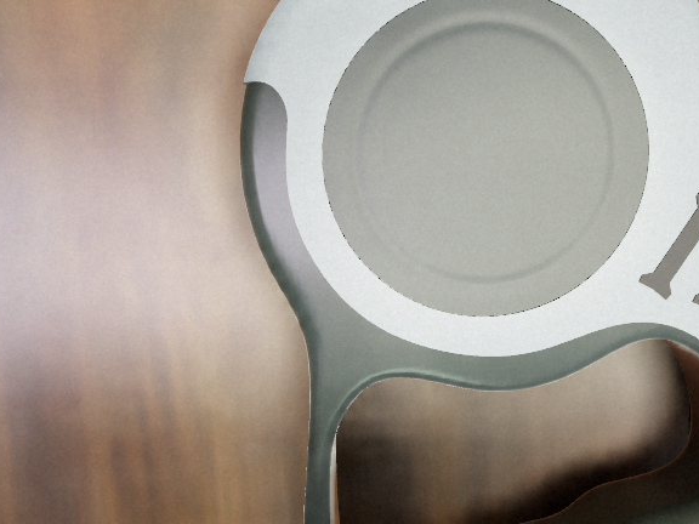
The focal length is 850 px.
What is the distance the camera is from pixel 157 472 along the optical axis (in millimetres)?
194

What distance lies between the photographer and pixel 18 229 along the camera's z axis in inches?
7.50

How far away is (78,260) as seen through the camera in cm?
19.1

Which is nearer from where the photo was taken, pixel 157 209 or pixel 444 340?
pixel 444 340

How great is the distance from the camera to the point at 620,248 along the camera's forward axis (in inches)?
5.82

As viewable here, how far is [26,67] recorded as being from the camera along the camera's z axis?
18.7 cm

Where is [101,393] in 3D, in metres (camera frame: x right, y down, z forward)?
(-0.056, 0.030, 0.193)

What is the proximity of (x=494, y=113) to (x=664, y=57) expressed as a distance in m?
0.03

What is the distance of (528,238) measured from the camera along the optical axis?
148mm

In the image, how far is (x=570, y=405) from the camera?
7.51 inches

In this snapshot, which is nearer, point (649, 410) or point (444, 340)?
point (444, 340)

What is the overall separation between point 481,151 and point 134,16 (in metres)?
0.09

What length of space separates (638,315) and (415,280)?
4.0 centimetres

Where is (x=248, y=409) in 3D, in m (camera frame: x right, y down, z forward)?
(-0.023, 0.033, 0.193)

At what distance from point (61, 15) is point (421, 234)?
0.10m

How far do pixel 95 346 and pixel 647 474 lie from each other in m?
0.12

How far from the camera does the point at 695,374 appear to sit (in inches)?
6.83

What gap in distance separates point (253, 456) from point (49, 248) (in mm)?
66

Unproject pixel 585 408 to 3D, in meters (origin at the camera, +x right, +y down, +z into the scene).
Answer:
(0.053, 0.033, 0.191)

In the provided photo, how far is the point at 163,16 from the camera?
0.609 feet

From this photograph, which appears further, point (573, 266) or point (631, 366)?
point (631, 366)
